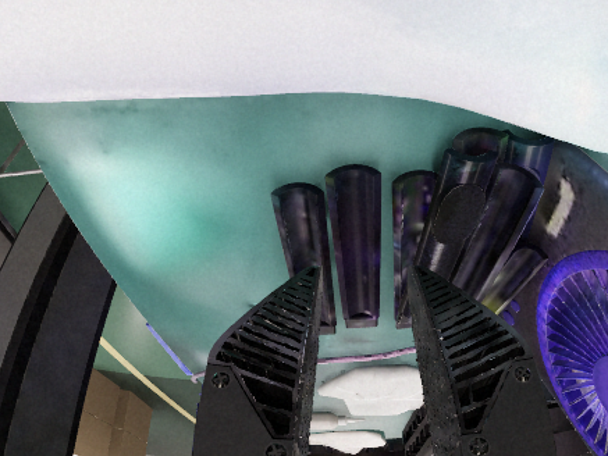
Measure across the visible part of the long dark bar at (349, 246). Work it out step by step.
Physical span: about 2.2 cm
Edges: (333, 246), (380, 246)
Span in pixels = 380 - 333 = 47 px
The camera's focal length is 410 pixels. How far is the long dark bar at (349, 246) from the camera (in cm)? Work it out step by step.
Depth = focal length * physical span / span in pixels = 410 * 2.2 / 47 = 19.2 cm
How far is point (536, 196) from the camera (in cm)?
14.6
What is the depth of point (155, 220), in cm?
19.0
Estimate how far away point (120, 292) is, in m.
1.648
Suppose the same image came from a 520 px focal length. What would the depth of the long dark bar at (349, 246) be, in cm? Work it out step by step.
Depth = focal length * physical span / span in pixels = 520 * 2.2 / 47 = 24.3 cm
